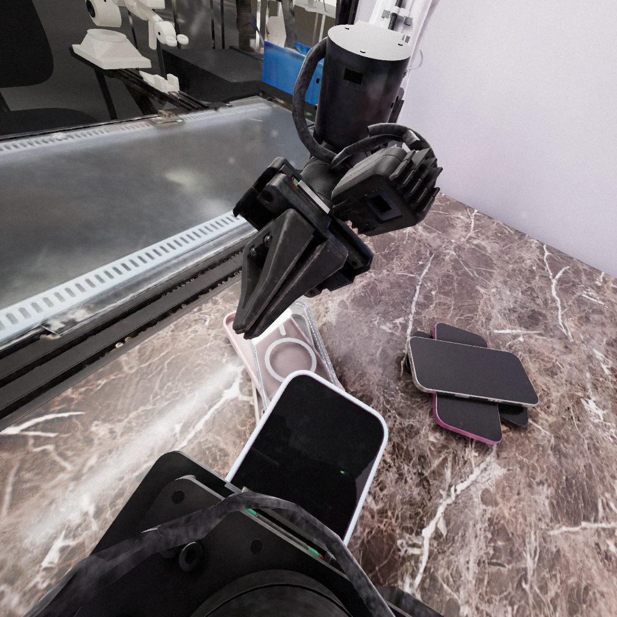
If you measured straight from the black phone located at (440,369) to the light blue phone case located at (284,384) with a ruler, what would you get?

8.9 in

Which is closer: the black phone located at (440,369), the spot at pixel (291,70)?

the black phone located at (440,369)

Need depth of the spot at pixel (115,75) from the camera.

32.0 in

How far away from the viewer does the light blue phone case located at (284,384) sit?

7.1 in

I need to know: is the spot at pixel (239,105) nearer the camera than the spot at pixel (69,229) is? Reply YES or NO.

NO

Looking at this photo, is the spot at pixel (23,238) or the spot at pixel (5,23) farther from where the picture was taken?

the spot at pixel (5,23)

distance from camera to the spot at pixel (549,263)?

22.9 in

